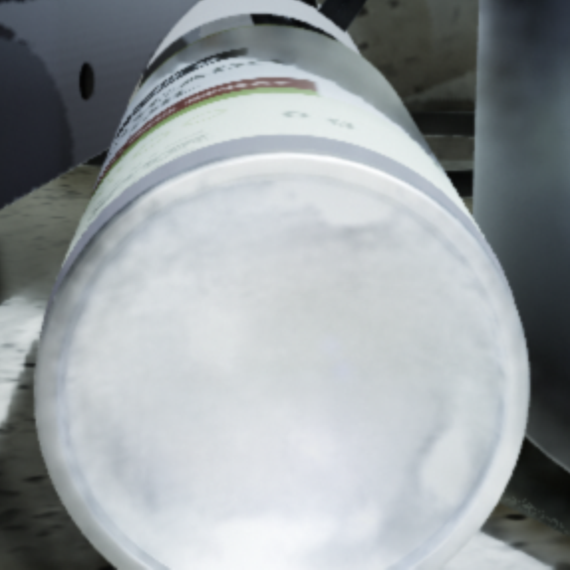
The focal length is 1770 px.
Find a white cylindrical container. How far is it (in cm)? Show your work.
Position in the image: (312, 342)
Edge pixels: (57, 278), (505, 278)
Span in the image = 505 - 57 = 448 px
True span ≈ 4.7 cm
Depth = focal length * true span / span in the image = 1770 * 4.7 / 448 = 18.6 cm
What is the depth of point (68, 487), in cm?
18.7
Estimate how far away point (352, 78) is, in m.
0.253
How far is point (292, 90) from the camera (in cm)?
22.3
